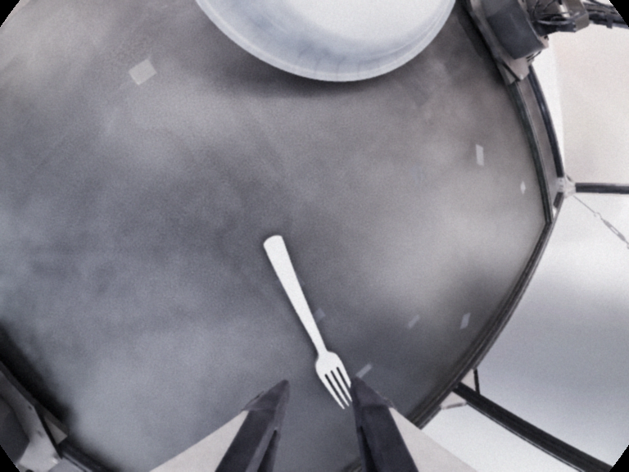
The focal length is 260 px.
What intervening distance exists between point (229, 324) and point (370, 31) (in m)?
0.26

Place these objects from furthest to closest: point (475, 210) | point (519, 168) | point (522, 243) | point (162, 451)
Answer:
point (522, 243) > point (519, 168) > point (475, 210) > point (162, 451)

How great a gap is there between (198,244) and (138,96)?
0.424 ft

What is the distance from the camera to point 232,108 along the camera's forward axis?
17.9 centimetres

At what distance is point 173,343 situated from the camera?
0.18m

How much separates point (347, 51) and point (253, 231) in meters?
0.16

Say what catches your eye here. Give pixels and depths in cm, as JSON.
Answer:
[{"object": "fork", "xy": [281, 257], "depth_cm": 20.3}]

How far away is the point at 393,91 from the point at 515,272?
386mm

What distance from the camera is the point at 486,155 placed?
0.30 meters

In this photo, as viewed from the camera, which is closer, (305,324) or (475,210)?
(305,324)

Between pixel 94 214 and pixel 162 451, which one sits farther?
pixel 162 451

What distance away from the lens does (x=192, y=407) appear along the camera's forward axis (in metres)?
0.19

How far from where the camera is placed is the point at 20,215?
0.12 meters

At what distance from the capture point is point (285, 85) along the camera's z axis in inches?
7.56

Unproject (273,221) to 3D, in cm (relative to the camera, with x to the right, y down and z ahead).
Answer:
(-3.2, -1.1, 20.2)

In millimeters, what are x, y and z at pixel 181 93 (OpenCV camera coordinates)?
(-103, -110, 162)

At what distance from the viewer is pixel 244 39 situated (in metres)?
0.14

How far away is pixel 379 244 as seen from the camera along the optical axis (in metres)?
0.24
